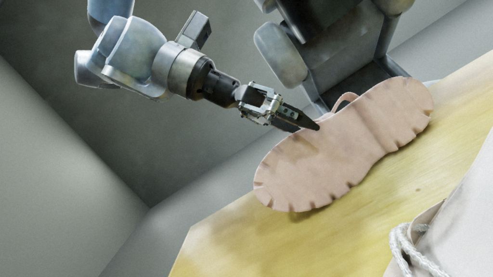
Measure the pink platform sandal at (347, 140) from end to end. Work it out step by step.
Real span ≈ 28.5 cm
Endpoints: (263, 205), (423, 84)
Apparent span = √((423 − 263)² + (205 − 84)²) = 201 px
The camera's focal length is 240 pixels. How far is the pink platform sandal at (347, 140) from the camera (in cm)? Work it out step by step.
Distance from the camera = focal length × real span / apparent span = 240 × 28.5 / 201 = 34.0 cm
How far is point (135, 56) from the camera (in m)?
0.329
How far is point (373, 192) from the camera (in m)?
0.307
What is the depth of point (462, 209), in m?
0.187
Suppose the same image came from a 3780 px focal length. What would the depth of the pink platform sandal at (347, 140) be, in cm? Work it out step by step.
Distance from the camera = focal length × real span / apparent span = 3780 × 28.5 / 201 = 536.0 cm
